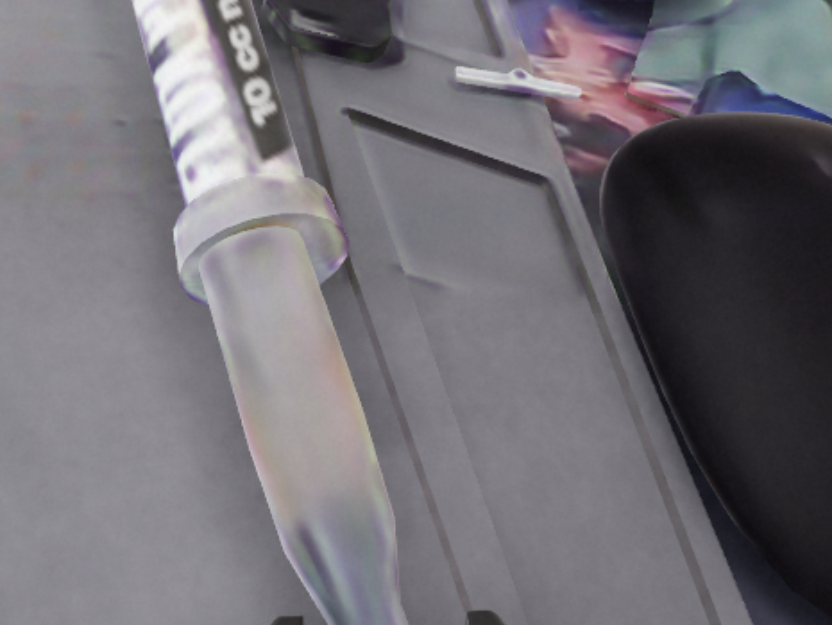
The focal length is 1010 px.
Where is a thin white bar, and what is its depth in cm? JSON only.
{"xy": [566, 92], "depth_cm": 20.7}
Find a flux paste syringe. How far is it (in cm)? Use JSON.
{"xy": [256, 199], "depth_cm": 12.6}
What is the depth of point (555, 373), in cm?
17.8
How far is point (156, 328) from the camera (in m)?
0.162
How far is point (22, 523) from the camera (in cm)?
14.1
